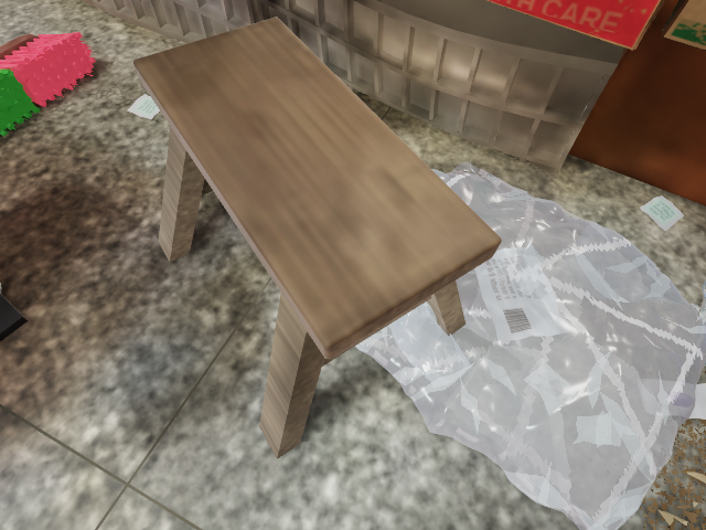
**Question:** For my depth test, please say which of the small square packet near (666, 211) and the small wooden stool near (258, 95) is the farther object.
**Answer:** the small square packet

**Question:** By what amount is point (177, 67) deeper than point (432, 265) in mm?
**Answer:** 88 millimeters

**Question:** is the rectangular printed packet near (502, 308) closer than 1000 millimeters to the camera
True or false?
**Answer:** true

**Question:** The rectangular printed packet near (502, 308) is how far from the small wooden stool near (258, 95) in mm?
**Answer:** 303 millimeters

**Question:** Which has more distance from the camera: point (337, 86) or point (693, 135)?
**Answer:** point (693, 135)

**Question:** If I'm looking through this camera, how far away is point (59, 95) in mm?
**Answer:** 640 millimeters

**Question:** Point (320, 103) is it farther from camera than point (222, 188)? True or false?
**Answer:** true

